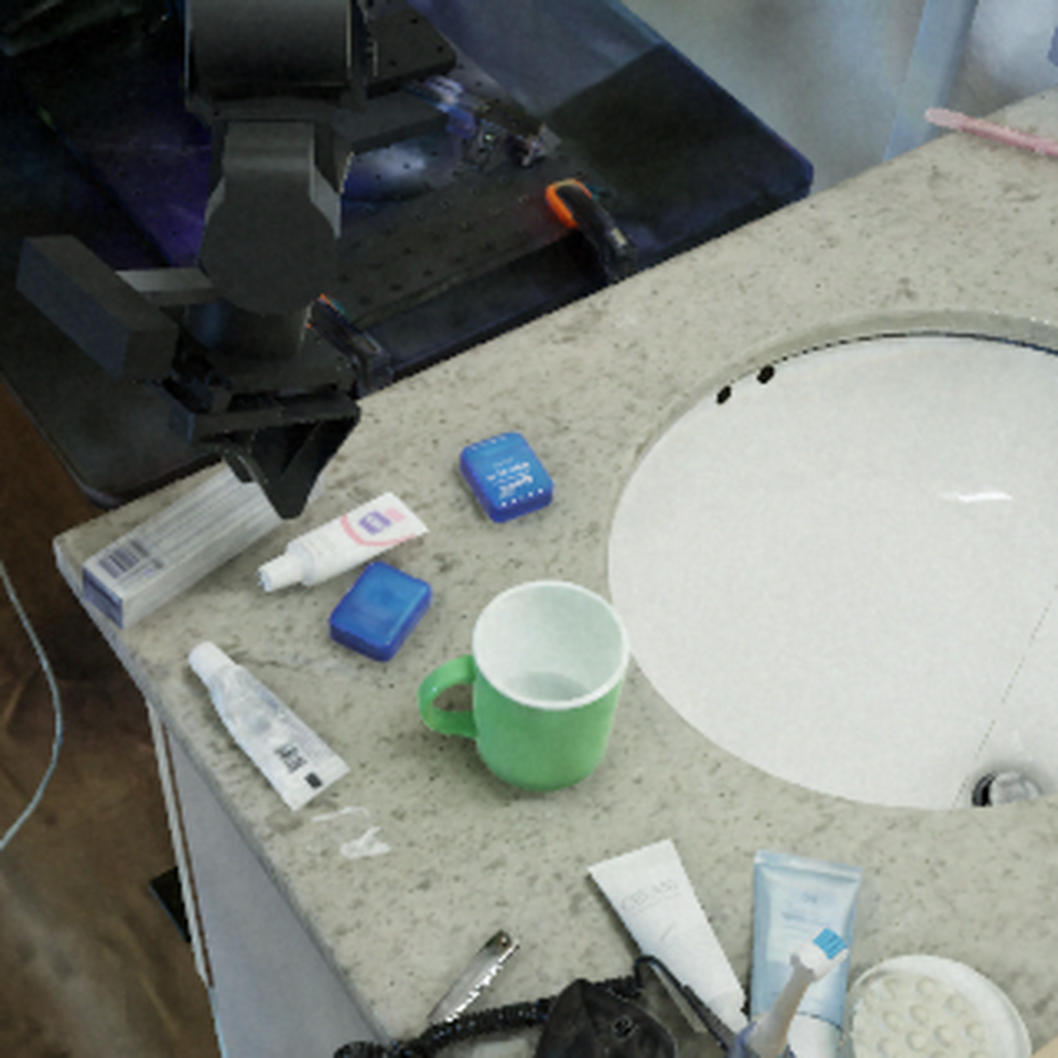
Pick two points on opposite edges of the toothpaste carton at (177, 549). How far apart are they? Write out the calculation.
Real size ≈ 4.2 cm
Endpoints: (154, 515), (198, 580)
Size in pixels = sqrt((198 - 154)^2 + (580 - 515)^2) = 78 px
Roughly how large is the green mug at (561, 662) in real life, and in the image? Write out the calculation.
Real size ≈ 10.5 cm
Endpoints: (481, 756), (611, 605)
Size in pixels = sqrt((611 - 481)^2 + (756 - 605)^2) = 199 px
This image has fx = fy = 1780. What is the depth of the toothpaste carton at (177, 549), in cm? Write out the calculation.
Distance = focal length * real size / size in pixels = 1780 * 4.2 / 78 = 95.8 cm
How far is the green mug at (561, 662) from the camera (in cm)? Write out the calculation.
Distance = focal length * real size / size in pixels = 1780 * 10.5 / 199 = 93.9 cm
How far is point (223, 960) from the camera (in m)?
1.311
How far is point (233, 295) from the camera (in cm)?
75.5
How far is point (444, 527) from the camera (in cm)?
102.0
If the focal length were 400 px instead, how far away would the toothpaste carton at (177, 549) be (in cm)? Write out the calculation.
Distance = focal length * real size / size in pixels = 400 * 4.2 / 78 = 21.5 cm
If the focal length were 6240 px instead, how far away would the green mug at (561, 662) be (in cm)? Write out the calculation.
Distance = focal length * real size / size in pixels = 6240 * 10.5 / 199 = 329.2 cm
